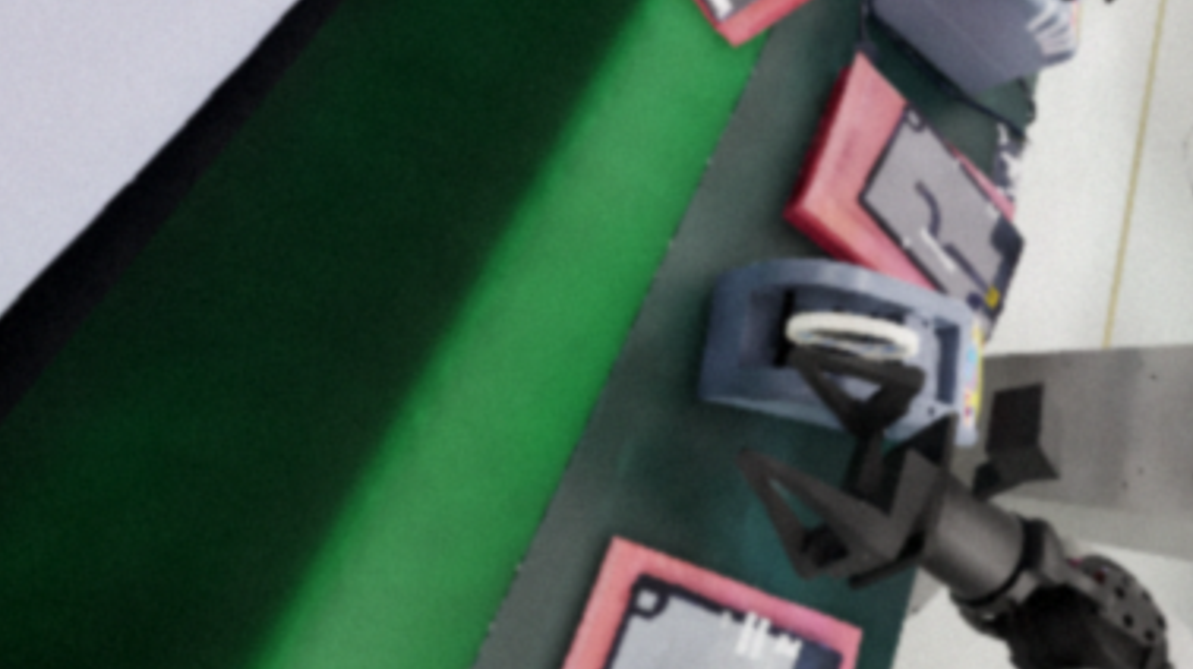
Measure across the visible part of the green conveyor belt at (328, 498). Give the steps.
True size ≈ 30.3 cm
Edge pixels: (95, 309), (488, 628)
Size in the image = √((488 - 95)² + (628 - 309)²) = 506 px
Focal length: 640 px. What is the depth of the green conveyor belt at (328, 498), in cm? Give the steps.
Depth = focal length · true size / size in the image = 640 · 30.3 / 506 = 38.3 cm
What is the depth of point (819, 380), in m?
0.408
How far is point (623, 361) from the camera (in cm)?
50.9
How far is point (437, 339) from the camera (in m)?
0.441
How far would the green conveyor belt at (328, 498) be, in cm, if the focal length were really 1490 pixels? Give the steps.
Depth = focal length · true size / size in the image = 1490 · 30.3 / 506 = 89.2 cm
